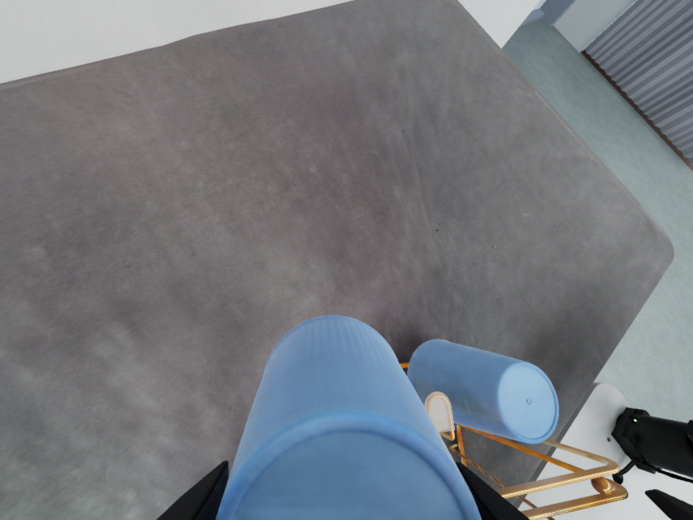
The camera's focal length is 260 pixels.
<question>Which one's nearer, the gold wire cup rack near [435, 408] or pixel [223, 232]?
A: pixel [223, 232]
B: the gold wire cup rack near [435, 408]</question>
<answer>B</answer>
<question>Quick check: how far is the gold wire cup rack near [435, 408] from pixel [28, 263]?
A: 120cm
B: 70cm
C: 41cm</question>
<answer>C</answer>
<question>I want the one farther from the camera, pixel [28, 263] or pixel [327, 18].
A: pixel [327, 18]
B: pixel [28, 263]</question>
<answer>A</answer>
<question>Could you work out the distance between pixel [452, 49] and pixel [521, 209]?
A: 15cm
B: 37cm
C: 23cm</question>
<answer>B</answer>
